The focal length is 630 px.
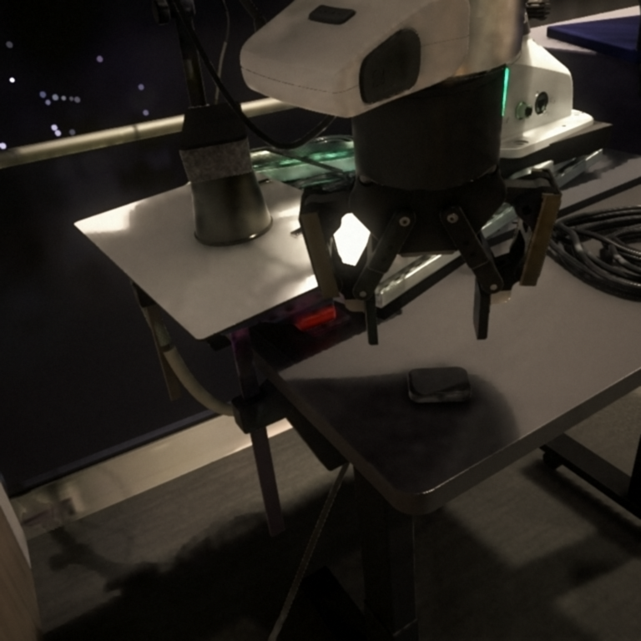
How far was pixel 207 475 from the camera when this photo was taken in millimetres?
1756

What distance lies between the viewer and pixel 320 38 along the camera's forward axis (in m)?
0.246

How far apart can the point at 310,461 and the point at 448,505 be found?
15.77 inches

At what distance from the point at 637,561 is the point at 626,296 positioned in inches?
44.19

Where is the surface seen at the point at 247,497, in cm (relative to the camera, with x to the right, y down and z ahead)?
(-19.3, 46.8, 166.7)

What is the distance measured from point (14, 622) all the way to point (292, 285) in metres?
1.016

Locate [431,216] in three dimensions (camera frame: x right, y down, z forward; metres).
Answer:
(0.061, -0.057, 0.347)

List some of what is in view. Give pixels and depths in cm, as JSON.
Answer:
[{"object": "black cable coil", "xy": [612, 241], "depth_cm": 56.6}, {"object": "black rectangular block", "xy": [204, 133], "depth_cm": 49.9}, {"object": "small rounded block", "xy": [442, 386], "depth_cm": 43.2}]

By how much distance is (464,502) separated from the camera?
1.586 meters

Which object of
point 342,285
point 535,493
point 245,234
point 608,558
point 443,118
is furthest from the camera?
point 535,493

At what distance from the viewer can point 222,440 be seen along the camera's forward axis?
73.93 inches

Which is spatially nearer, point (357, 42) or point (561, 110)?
point (357, 42)

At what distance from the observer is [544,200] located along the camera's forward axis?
0.333 meters

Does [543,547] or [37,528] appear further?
[37,528]

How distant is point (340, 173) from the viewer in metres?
0.725

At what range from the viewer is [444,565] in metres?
1.428

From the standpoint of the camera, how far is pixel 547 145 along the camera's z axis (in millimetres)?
658

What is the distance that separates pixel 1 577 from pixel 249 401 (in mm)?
918
